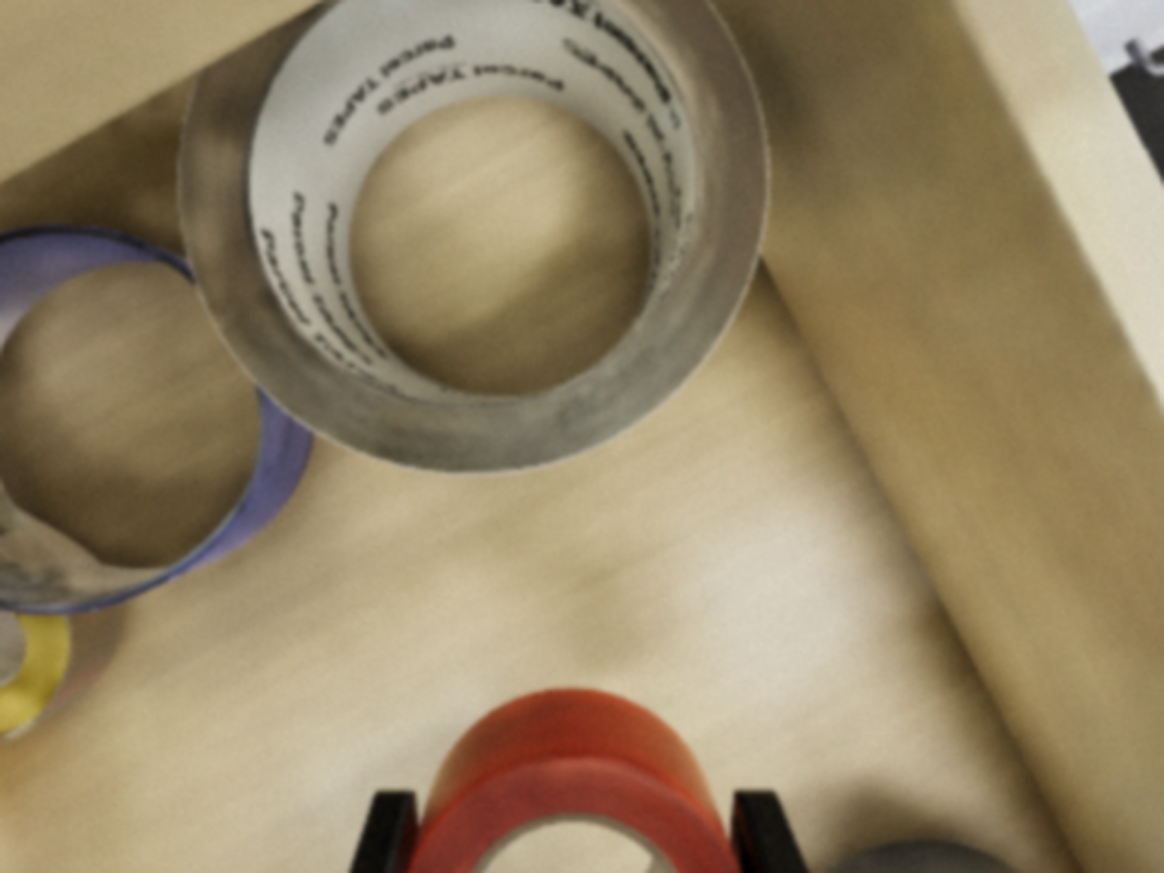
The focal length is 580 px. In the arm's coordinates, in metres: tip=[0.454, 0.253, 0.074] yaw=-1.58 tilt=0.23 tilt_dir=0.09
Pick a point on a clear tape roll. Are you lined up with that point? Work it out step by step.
Clear tape roll: pixel (305, 100)
Spot straight below the gripper: (568, 687)
Error right in the picture ≈ -0.050 m
Error up in the picture ≈ 0.132 m
Picture right, in the arm's axes = (cos(yaw), sin(yaw)) = (cos(-1.58), sin(-1.58)) = (-0.009, -1.000)
Picture up, in the arm's axes = (-sin(yaw), cos(yaw)) = (1.000, -0.009)
Move = error right * picture right + error up * picture up = -0.050 * (-0.009, -1.000) + 0.132 * (1.000, -0.009) = (0.132, 0.049) m
Target = tip + move = (0.454, 0.253) + (0.132, 0.049) = (0.586, 0.302) m
Distance to move = sqrt(0.132^2 + 0.049^2) = 0.141 m
Lined up (within 0.02 m)? 0.141 >= 0.02, so no
